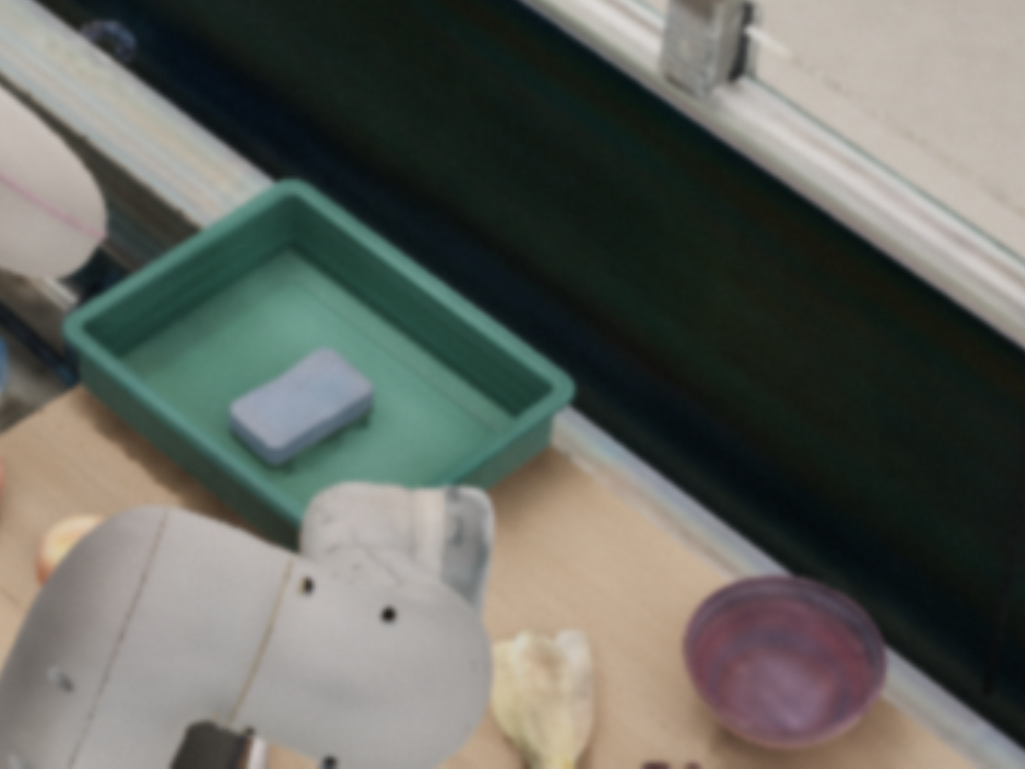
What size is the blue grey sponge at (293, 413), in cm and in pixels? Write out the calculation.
Physical size ~ 11.5 cm
Opposite edges: (241, 447), (358, 373)
Size in the image = sqrt((358 - 241)**2 + (447 - 373)**2) = 138 px
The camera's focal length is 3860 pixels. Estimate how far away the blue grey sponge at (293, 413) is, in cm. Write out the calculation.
Distance = focal length * physical size / size in the image = 3860 * 11.5 / 138 = 321.7 cm
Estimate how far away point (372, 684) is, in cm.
208.1
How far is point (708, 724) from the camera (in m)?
2.948
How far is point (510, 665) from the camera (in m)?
2.975
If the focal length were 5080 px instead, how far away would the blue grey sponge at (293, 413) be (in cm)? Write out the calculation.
Distance = focal length * physical size / size in the image = 5080 * 11.5 / 138 = 423.3 cm
